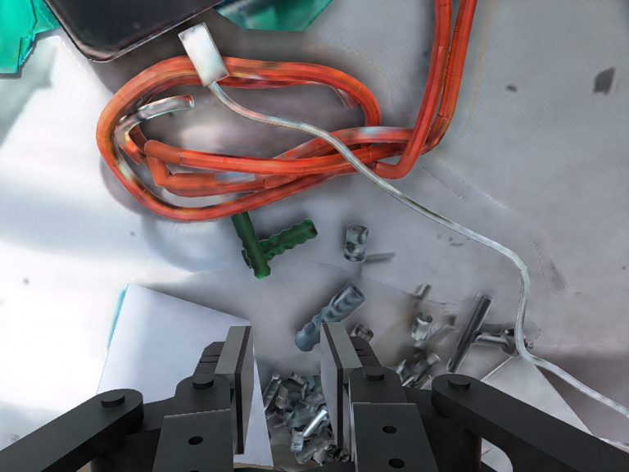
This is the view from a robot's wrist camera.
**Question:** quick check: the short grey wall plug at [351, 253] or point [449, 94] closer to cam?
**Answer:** point [449, 94]

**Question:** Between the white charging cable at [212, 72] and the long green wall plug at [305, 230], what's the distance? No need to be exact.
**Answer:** 8 centimeters

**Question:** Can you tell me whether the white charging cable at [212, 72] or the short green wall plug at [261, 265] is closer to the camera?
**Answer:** the white charging cable

